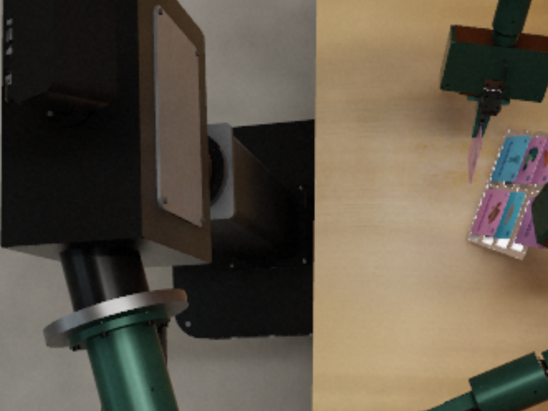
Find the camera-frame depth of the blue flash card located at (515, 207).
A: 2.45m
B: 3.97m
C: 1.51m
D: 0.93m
C
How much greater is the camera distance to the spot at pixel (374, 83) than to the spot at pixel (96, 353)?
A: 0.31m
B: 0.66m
B
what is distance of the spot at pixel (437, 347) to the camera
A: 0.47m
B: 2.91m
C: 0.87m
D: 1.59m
D
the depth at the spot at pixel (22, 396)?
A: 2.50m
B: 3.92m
A
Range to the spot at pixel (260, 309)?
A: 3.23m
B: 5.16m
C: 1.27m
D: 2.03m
D
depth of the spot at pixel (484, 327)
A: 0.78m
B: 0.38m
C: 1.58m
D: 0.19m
C
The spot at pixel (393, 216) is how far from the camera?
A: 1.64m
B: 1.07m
A
